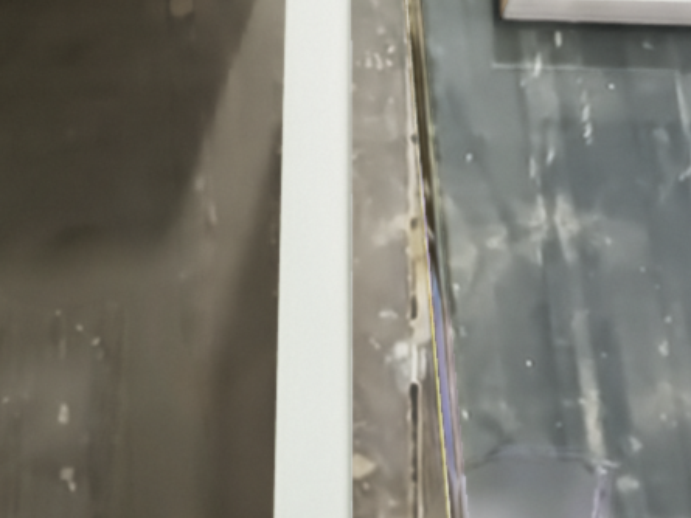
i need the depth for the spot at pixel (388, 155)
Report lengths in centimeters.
33.1 centimeters
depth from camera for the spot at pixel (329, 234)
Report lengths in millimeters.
172 millimeters
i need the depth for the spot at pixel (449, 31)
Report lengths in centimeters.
34.6 centimeters
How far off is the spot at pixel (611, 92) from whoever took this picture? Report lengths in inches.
13.4 inches
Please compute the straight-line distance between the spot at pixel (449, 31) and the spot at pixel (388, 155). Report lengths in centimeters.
7.7 centimeters
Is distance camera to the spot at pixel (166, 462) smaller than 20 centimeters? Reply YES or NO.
NO
